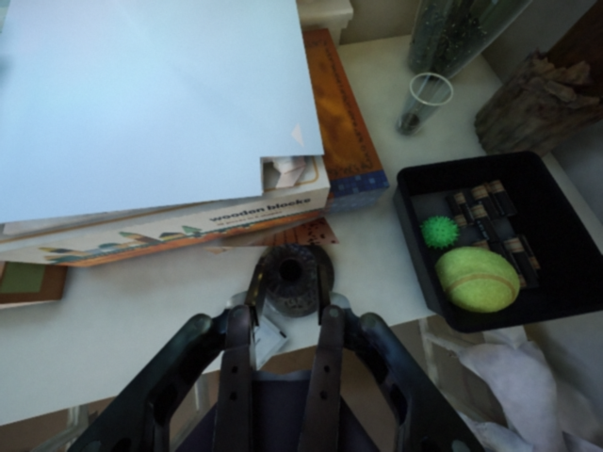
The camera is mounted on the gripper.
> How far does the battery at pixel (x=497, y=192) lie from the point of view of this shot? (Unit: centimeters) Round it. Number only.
25
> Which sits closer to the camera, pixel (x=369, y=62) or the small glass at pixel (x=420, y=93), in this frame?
small glass at pixel (x=420, y=93)
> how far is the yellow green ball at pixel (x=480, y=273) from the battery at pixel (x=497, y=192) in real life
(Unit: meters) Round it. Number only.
0.15
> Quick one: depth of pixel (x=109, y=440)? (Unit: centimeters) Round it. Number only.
6
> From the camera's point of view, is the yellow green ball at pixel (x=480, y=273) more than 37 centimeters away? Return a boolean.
false
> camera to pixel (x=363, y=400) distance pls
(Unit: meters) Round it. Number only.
1.08
